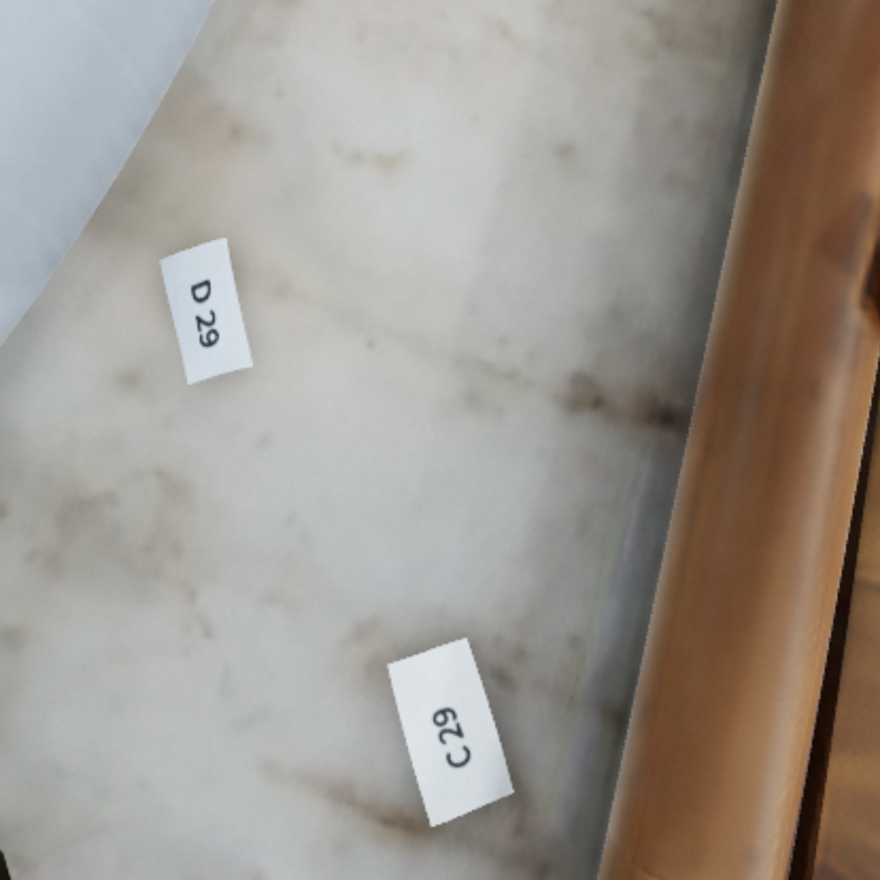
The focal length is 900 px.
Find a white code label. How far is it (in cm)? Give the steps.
Location: (443, 740)
Edges: (426, 652), (473, 809)
Apparent size = sqrt((473 - 426)^2 + (809 - 652)^2) = 164 px
Actual size: about 4.0 cm
Distance from the camera = focal length * actual size / apparent size = 900 * 4.0 / 164 = 22.0 cm
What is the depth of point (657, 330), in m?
0.24
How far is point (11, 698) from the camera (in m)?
0.23
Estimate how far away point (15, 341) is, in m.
0.25
